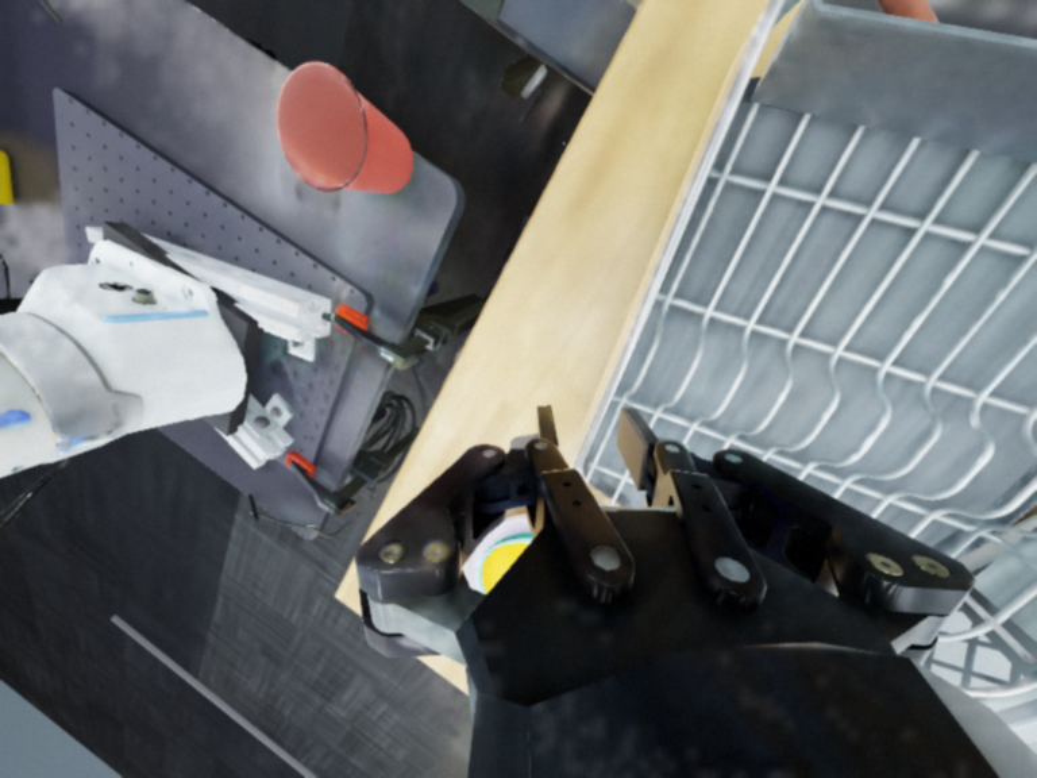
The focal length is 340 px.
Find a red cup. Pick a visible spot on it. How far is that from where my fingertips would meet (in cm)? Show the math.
Where the fingertips would meet: at (585, 424), depth ≈ 17.1 cm
Red cup: at (323, 116), depth ≈ 28.7 cm
Ahead = object depth − fingertip depth = 28.7 − 17.1 = 11.6 cm
Right of the fingertips ≈ -19.5 cm
Down from the fingertips ≈ -24.4 cm
Distance = √(ahead² + right² + down²) = √(11.6² + (-19.5)² + (-24.4)²) = 33.3 cm
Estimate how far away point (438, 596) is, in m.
0.077
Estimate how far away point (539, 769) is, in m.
0.038
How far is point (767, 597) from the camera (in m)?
0.070
